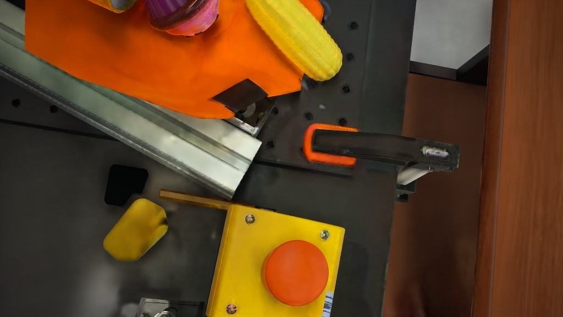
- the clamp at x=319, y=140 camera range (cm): 46.8
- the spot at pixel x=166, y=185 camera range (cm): 47.5
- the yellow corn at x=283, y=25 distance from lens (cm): 44.6
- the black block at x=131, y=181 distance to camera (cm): 45.9
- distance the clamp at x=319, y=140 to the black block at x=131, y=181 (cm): 13.3
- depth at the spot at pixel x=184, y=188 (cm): 47.7
